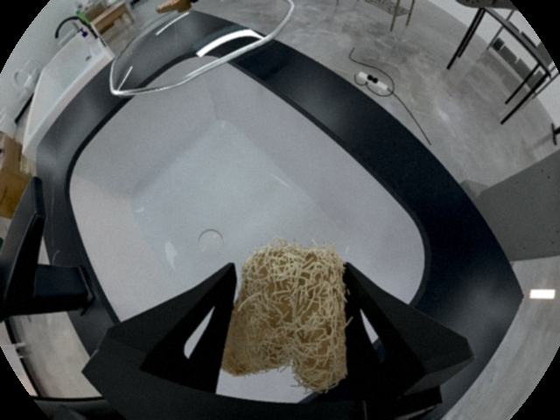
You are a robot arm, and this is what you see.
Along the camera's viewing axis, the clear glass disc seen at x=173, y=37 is 18.2 cm out.
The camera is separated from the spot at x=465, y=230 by 16.9 cm.
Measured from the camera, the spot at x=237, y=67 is 24.0 cm away.
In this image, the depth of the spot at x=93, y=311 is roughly 16.5 cm.
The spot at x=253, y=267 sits 9.5 cm from the camera.
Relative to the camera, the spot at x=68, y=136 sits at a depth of 23.3 cm.
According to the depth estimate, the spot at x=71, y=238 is 18.8 cm from the camera.
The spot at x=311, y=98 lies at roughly 21.1 cm from the camera.
